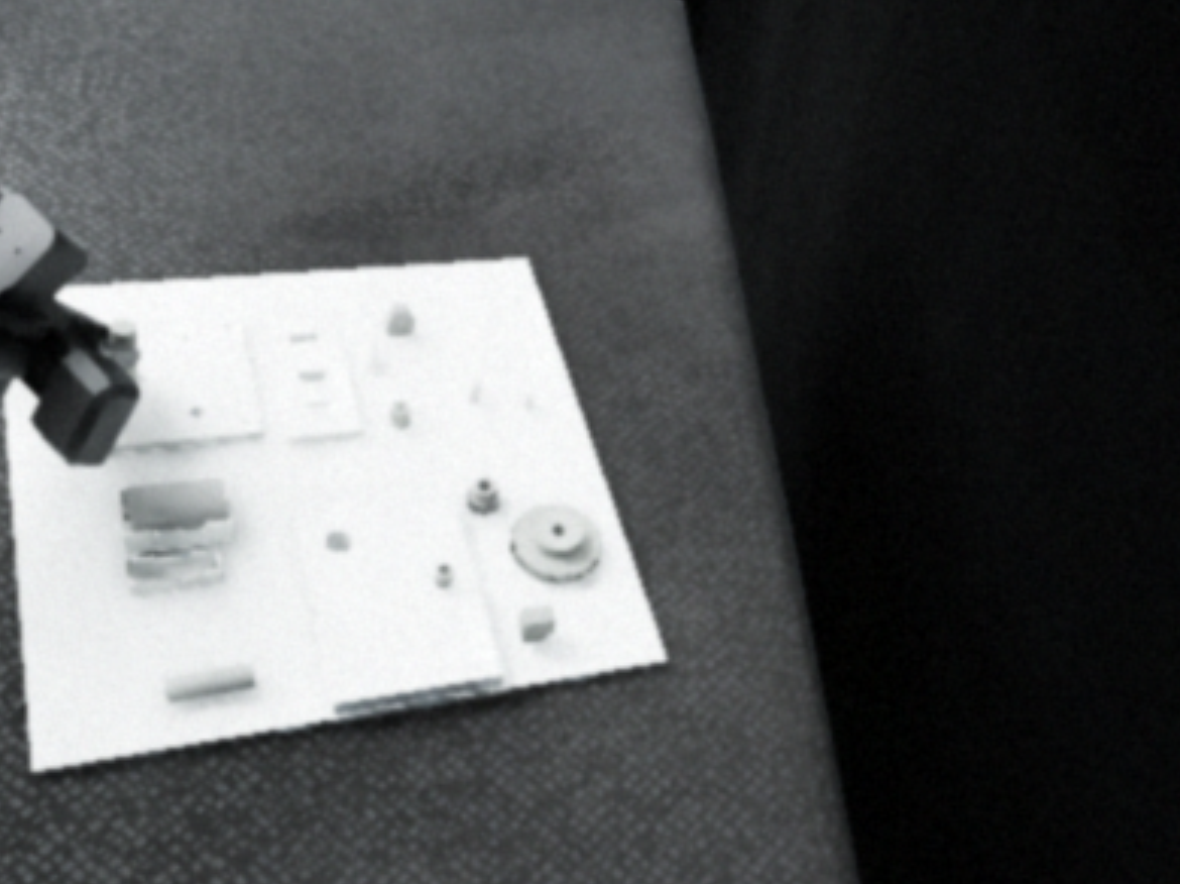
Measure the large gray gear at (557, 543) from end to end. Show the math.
Actual size: about 6.1 cm
Edge pixels: (511, 543), (601, 543)
Size in the image = 601 - 511 = 90 px
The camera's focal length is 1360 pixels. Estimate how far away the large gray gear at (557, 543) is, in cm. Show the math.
Depth = focal length * actual size / size in the image = 1360 * 6.1 / 90 = 92.2 cm
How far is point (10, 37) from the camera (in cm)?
111.7
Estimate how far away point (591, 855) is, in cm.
82.5
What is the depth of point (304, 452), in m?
0.940
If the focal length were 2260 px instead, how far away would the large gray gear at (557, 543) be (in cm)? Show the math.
Depth = focal length * actual size / size in the image = 2260 * 6.1 / 90 = 153.2 cm
